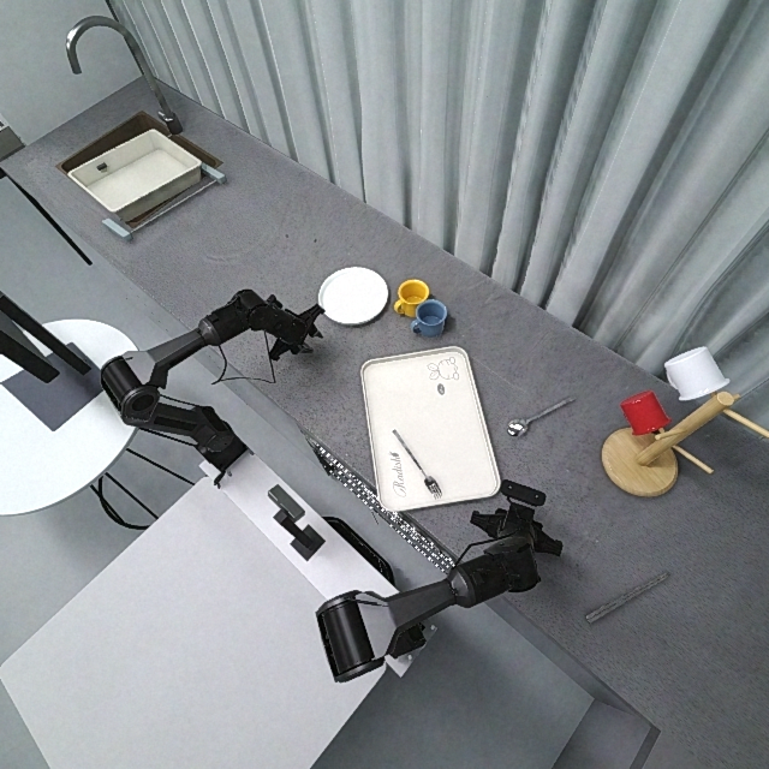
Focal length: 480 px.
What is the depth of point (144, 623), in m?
1.029
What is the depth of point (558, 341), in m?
1.166
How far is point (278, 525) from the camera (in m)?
1.108
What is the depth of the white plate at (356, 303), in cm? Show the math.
Physical span ≈ 17.9 cm
Edges: (318, 296), (386, 296)
Apparent span = 386 - 318 = 68 px
Depth = focal length * physical span / apparent span = 480 * 17.9 / 68 = 126.4 cm
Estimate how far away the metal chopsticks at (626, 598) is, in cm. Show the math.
Physical span ≈ 18.5 cm
Edges: (587, 619), (670, 575)
Apparent span = sqrt((670 - 587)^2 + (619 - 575)^2) = 94 px
Depth = focal length * physical span / apparent span = 480 * 18.5 / 94 = 94.5 cm
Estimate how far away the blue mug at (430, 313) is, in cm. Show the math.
Physical span ≈ 9.0 cm
Edges: (424, 335), (435, 300)
Apparent span = sqrt((435 - 424)^2 + (335 - 300)^2) = 37 px
Depth = focal length * physical span / apparent span = 480 * 9.0 / 37 = 116.8 cm
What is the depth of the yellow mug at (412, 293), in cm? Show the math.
Physical span ≈ 9.0 cm
Edges: (406, 314), (417, 280)
Apparent span = sqrt((417 - 406)^2 + (314 - 280)^2) = 36 px
Depth = focal length * physical span / apparent span = 480 * 9.0 / 36 = 120.0 cm
